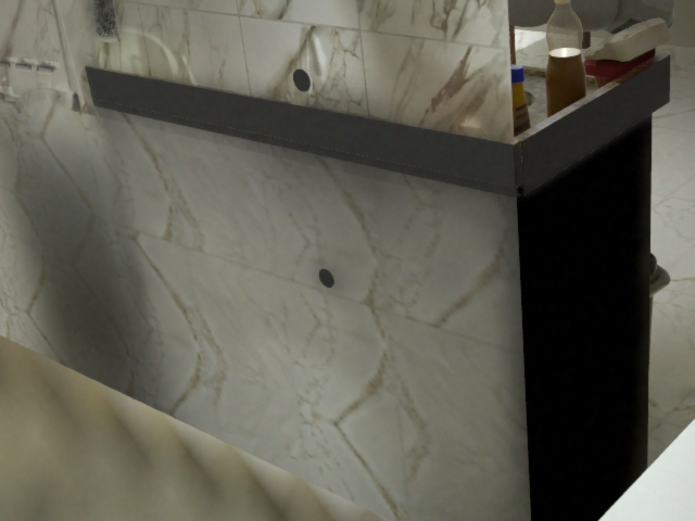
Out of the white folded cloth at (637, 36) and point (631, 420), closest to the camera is the white folded cloth at (637, 36).
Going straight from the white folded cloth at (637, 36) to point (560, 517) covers 95 cm.
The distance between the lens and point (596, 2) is 219 cm.
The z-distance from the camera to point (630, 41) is 202 cm.
